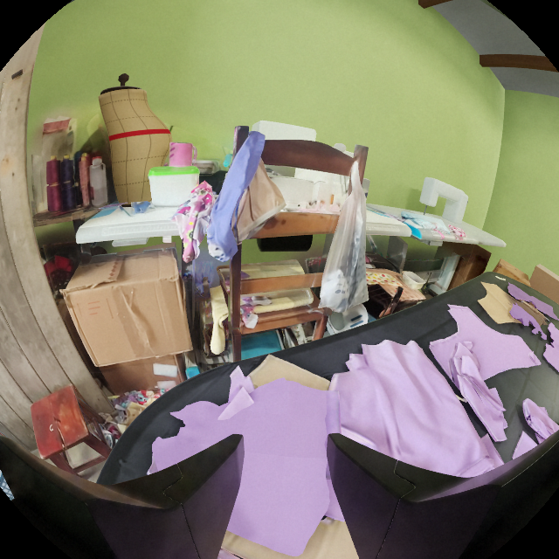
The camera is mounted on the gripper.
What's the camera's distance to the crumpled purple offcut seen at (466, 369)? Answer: 9.4 inches
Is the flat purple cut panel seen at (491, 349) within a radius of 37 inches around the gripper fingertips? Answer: yes
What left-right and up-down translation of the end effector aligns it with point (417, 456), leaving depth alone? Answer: right 4.7 inches / down 3.2 inches
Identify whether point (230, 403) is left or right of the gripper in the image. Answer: left
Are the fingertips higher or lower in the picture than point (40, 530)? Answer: higher
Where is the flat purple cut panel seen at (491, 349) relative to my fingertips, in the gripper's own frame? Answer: right 14.9 inches / down 1.3 inches / forward 9.0 inches
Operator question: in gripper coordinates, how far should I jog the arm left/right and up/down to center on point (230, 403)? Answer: left 1.8 inches / down 1.2 inches
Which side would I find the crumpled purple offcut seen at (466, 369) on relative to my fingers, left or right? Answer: right
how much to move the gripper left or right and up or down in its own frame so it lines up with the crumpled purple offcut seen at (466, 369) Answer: right 9.9 inches / down 1.4 inches
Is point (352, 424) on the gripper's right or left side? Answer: right
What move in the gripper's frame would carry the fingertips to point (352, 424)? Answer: right 2.5 inches / down 2.1 inches / forward 4.6 inches
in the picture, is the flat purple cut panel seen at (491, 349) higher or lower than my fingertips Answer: higher
